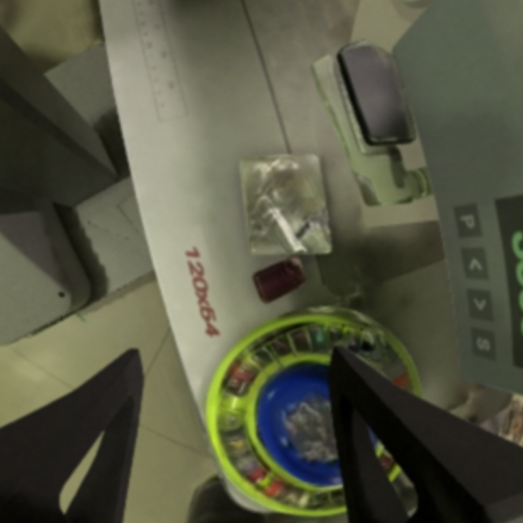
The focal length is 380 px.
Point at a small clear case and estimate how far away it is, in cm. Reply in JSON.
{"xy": [294, 196], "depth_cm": 24.5}
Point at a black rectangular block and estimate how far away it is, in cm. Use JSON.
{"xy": [367, 134], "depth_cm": 14.2}
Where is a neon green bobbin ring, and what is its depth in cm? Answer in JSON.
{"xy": [231, 438], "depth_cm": 21.8}
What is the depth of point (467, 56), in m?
0.106
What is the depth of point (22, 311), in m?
0.572
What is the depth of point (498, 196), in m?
0.108
